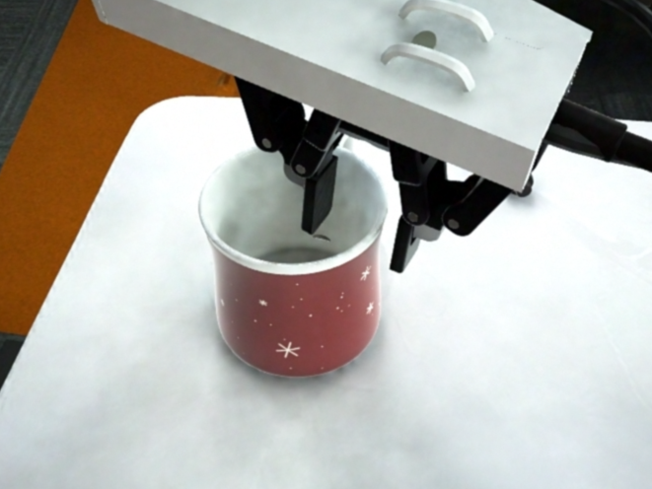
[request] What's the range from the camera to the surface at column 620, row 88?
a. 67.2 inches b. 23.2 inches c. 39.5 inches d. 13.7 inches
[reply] a
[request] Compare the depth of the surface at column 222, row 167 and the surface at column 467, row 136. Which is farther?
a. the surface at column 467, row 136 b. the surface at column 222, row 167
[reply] b
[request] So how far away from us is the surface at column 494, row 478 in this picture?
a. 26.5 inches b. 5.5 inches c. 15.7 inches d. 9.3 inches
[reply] c
